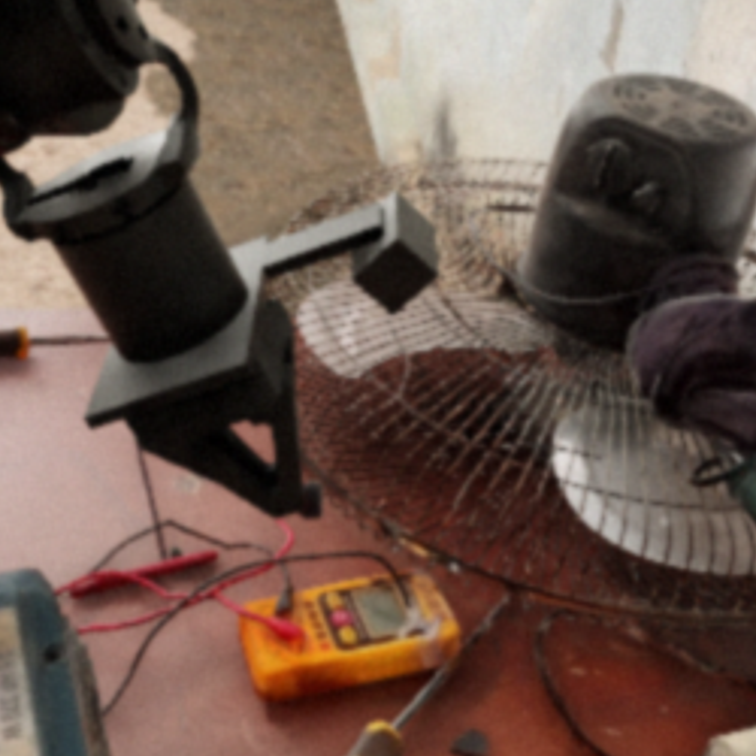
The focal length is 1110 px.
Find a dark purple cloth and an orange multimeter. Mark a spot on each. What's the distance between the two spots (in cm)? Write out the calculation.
Dark purple cloth: pixel (739, 403), depth: about 53.9 cm
Orange multimeter: pixel (334, 639), depth: about 55.1 cm
Difference across the image: about 23.0 cm
Depth difference = 55.1 - 53.9 = 1.2 cm
Straight-line distance = sqrt(difference across the image^2 + depth difference^2) = sqrt(23.0^2 + 1.2^2) = 23.0 cm
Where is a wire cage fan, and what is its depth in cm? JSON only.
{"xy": [627, 158], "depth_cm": 60.0}
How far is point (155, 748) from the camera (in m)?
0.518
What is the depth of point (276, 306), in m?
0.462
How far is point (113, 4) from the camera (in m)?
0.360
